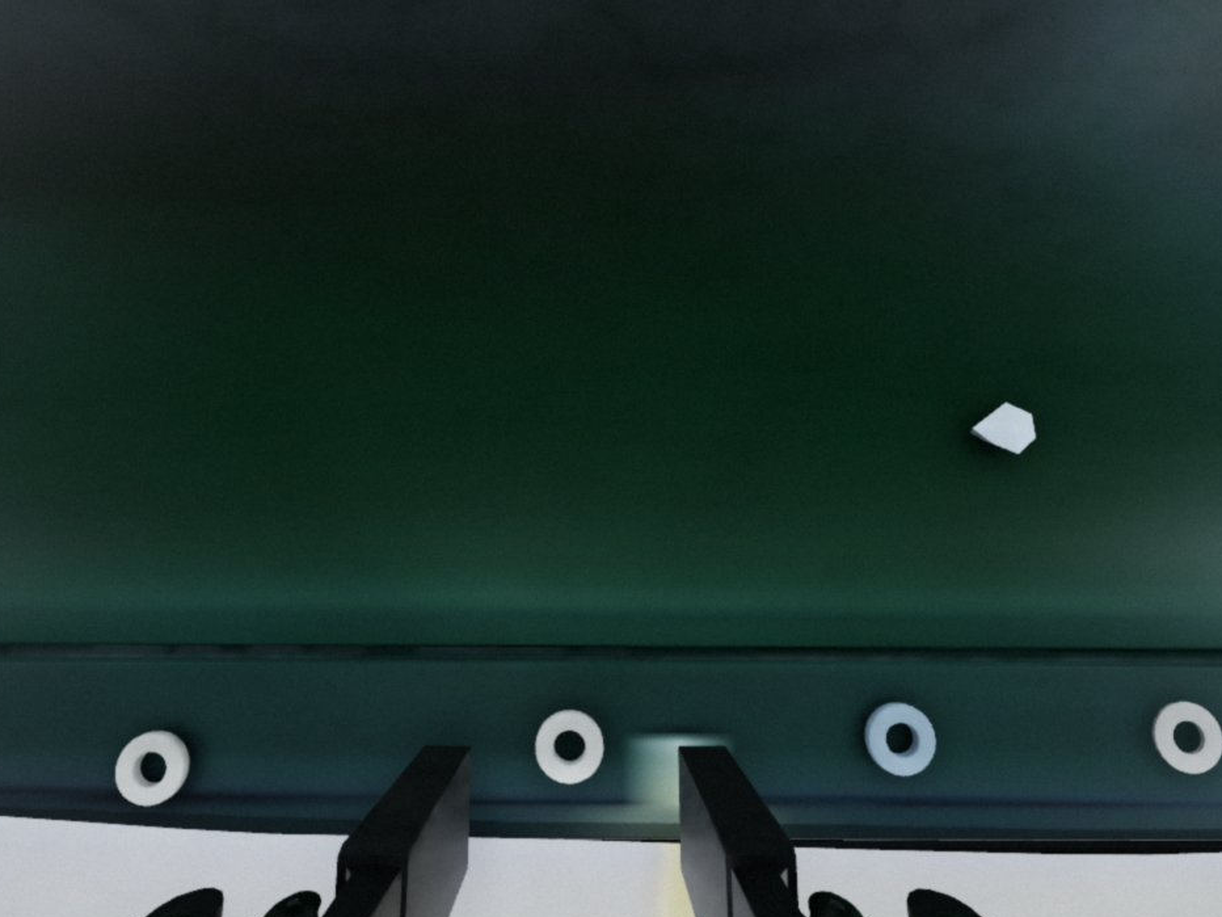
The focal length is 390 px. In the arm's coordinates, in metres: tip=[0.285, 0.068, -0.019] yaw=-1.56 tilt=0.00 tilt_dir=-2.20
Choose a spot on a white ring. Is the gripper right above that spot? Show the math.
White ring: at (551, 768)
Going straight down, the gripper lands at: (577, 728)
Gap right in the picture ≈ -0.005 m
Gap up in the picture ≈ -0.007 m
Picture right, in the arm's axes = (cos(yaw), sin(yaw)) = (cos(-1.56), sin(-1.56)) = (0.011, -1.000)
Picture up, in the arm's axes = (-sin(yaw), cos(yaw)) = (1.000, 0.011)
Move = gap right · picture right + gap up · picture up = -0.005 · (0.011, -1.000) + (-0.007) · (1.000, 0.011) = (-0.007, 0.005) m
Goal = tip + move = (0.285, 0.068) + (-0.007, 0.005) = (0.278, 0.073) m
Distance to move = √((-0.007)² + 0.005²) = 0.009 m
Lined up (within 0.02 m)? 0.009 < 0.02, so yes
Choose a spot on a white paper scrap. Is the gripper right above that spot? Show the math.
White paper scrap: at (1020, 430)
Going straight down, the gripper lands at: (577, 728)
Gap right in the picture ≈ 0.105 m
Gap up in the picture ≈ 0.065 m
Picture right, in the arm's axes = (cos(yaw), sin(yaw)) = (cos(-1.56), sin(-1.56)) = (0.011, -1.000)
Picture up, in the arm's axes = (-sin(yaw), cos(yaw)) = (1.000, 0.011)
Move = gap right · picture right + gap up · picture up = 0.105 · (0.011, -1.000) + 0.065 · (1.000, 0.011) = (0.066, -0.104) m
Goal = tip + move = (0.285, 0.068) + (0.066, -0.104) = (0.351, -0.036) m
Distance to move = √(0.066² + (-0.104)²) = 0.123 m
Lined up (within 0.02 m)? 0.123 ≥ 0.02, so no
